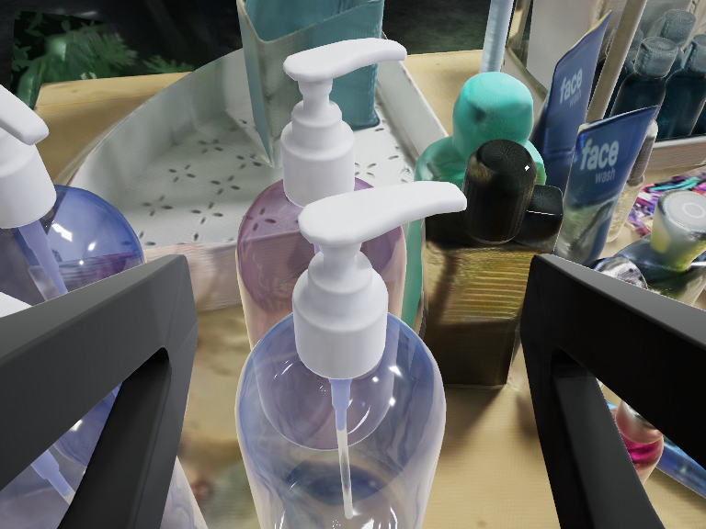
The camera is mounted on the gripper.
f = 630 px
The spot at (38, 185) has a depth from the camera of 219 millimeters.
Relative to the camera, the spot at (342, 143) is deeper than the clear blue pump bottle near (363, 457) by 36 millimeters.
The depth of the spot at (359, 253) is 168 millimeters.
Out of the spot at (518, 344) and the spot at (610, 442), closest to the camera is the spot at (610, 442).
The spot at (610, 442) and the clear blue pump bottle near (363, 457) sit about 115 millimeters from each other.
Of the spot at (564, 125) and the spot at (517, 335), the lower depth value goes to the spot at (517, 335).
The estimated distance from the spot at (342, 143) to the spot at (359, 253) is 64 millimeters.
